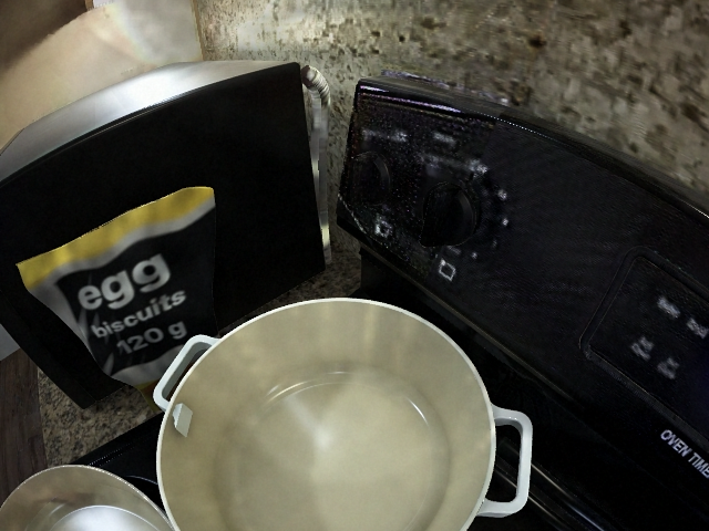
(1) Tell me which of the cream pot at (414, 404) and the burner knob at (458, 207) sits nearer to the lens.
Solution: The burner knob
(2) Depth to the point at (629, 509), please. [centimeters] Round it. Say it as you would aloud.
Solution: Twenty centimetres
(3) Compute the depth of the point at (209, 121) in camera coordinates. [centimeters] Round it. Say it as you would aloud.
Solution: Thirty-four centimetres
(4) depth check: the point at (78, 261) beyond the point at (170, 117)? (Y/N)
Solution: N
(5) The point at (310, 201): less than 100 centimetres from camera? (Y/N)
Solution: Y
